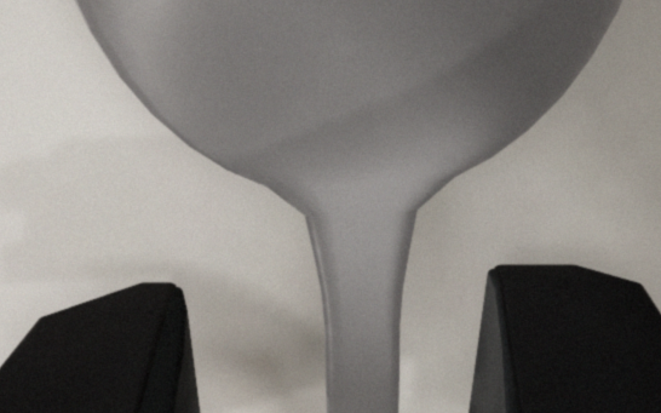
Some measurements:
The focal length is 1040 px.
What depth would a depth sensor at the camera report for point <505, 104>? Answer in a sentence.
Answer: The distance between the lens and point <505, 104> is 2.7 inches.
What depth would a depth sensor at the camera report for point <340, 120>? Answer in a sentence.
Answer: The distance between the lens and point <340, 120> is 2.7 inches.
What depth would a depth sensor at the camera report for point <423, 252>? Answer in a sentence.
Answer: The distance between the lens and point <423, 252> is 3.5 inches.
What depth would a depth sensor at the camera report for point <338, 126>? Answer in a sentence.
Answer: The distance between the lens and point <338, 126> is 2.7 inches.
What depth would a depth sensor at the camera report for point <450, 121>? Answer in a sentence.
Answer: The distance between the lens and point <450, 121> is 2.7 inches.
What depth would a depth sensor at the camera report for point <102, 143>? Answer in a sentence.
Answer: The distance between the lens and point <102, 143> is 3.2 inches.
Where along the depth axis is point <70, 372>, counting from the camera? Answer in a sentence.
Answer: In this image, the depth of point <70, 372> is roughly 2.8 inches.
